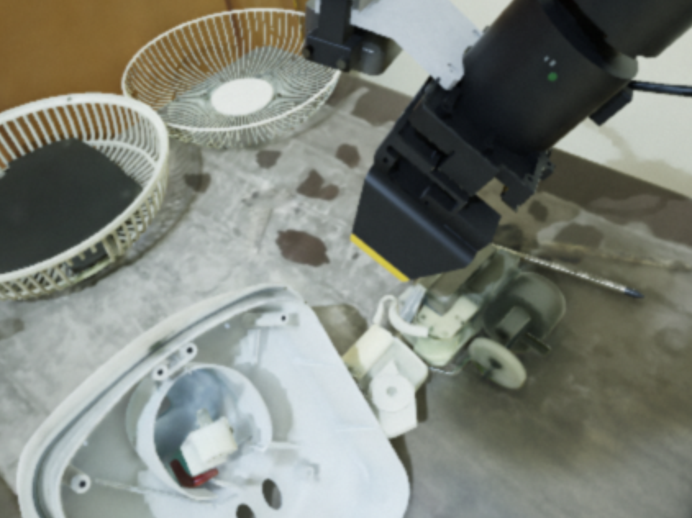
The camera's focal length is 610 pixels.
What's the depth of the fan motor assembly at (433, 307) in this frame? Reply in plain English.
Answer: I'd estimate 41.4 cm.
Estimate the distance from the camera to the cream wire fan guard at (261, 94). Reply in plain English.
Answer: 68.9 cm.
I want to know how far the white plastic fan housing at (174, 431) is from the camera. Reply in plain English.
Answer: Somewhere near 36.3 cm.
Does the camera see the spot at pixel (448, 384) at a greater distance than the spot at pixel (100, 168)? Reply YES or NO.
Answer: NO
How far from the spot at pixel (273, 136) is the fan motor assembly at (433, 307)? Reply in plain English.
Answer: The distance is about 28.6 cm.
